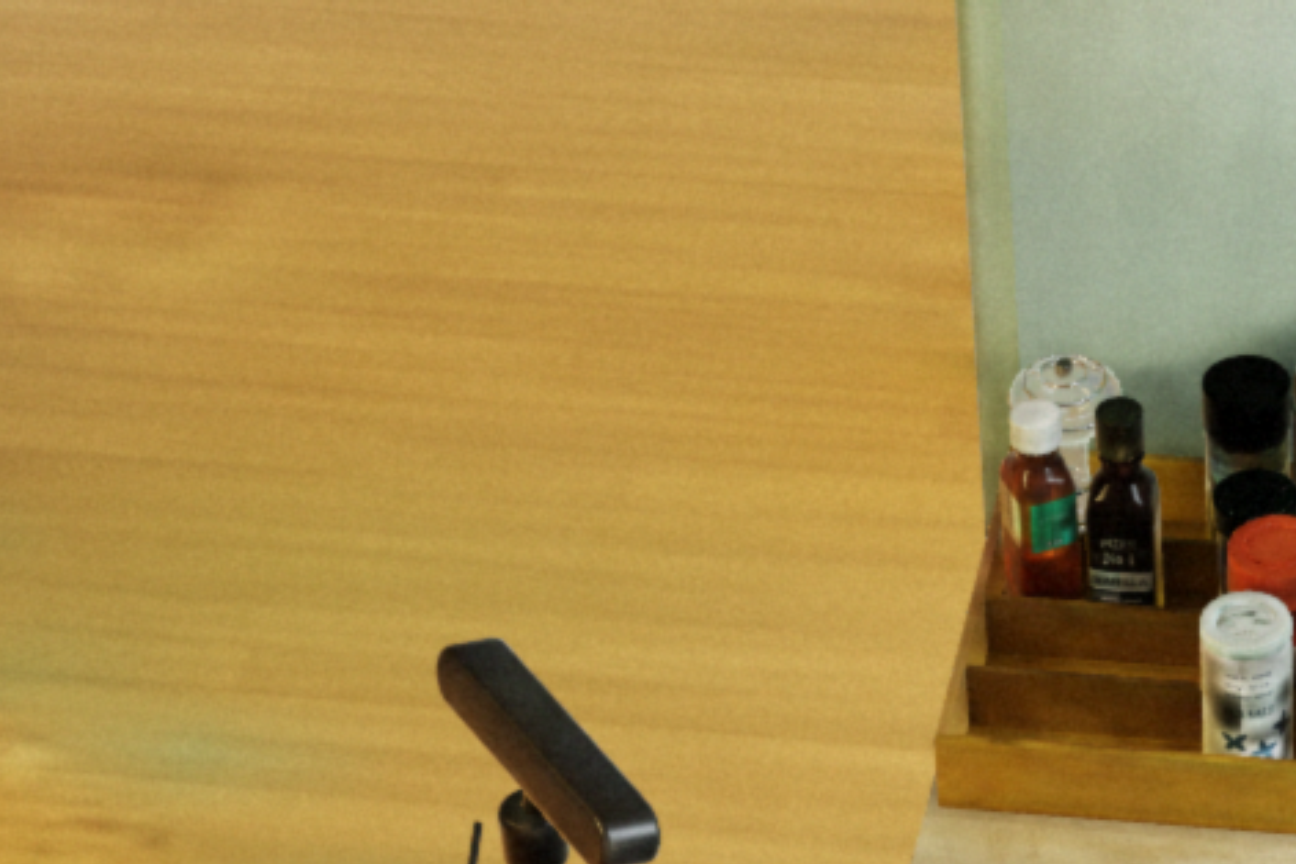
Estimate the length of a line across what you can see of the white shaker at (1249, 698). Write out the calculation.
True size ≈ 4.8 cm
Edges: (1203, 698), (1292, 698)
Apparent size = 1292 - 1203 = 89 px
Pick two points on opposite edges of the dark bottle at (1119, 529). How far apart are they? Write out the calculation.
True size ≈ 4.3 cm
Edges: (1084, 530), (1161, 528)
Apparent size = √((1161 - 1084)² + (530 - 528)²) = 77 px
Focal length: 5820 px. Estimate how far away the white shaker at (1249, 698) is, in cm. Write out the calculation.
Distance = focal length · true size / apparent size = 5820 · 4.8 / 89 = 313.9 cm
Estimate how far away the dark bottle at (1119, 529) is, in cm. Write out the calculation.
Distance = focal length · true size / apparent size = 5820 · 4.3 / 77 = 325.0 cm
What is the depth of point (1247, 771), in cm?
314.4
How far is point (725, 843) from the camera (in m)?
4.55
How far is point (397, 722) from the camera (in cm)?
468.6
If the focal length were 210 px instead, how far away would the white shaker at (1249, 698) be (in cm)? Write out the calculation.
Distance = focal length · true size / apparent size = 210 · 4.8 / 89 = 11.3 cm
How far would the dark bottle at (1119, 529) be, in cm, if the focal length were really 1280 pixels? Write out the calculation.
Distance = focal length · true size / apparent size = 1280 · 4.3 / 77 = 71.5 cm
